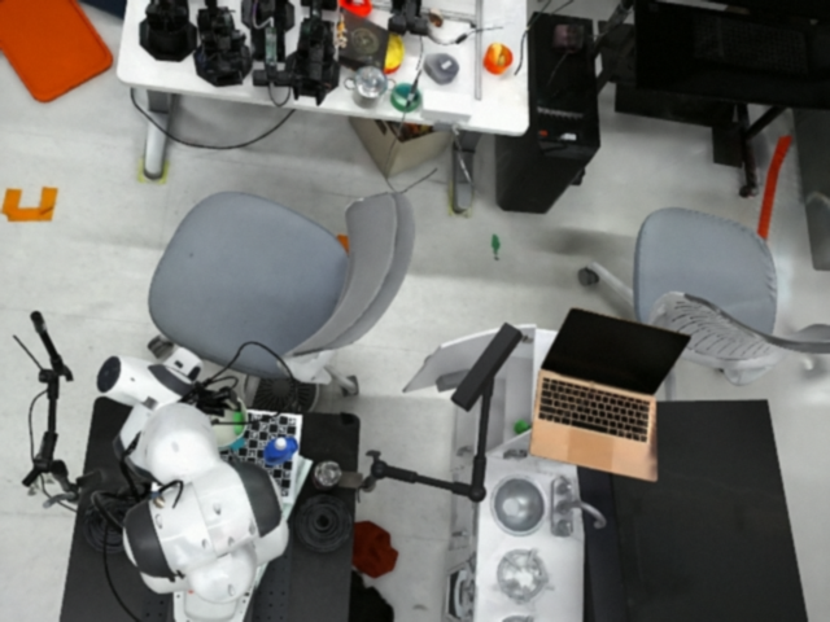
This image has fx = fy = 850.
Give your best guess for how wide the laptop at column 598, row 379 is. Tell me briefly. The width of the laptop at column 598, row 379 is 0.31m.
Estimate the distance between the camera and the gray office chair at column 297, row 292. Answer in a sentence. From the lens, the gray office chair at column 297, row 292 is about 2.34m away.
Taking depth into account, what's the distance between the office chair at column 682, row 289 and the laptop at column 598, row 379? Answer in a sentence. A string stretched from the office chair at column 682, row 289 to the laptop at column 598, row 379 would measure 0.75m.
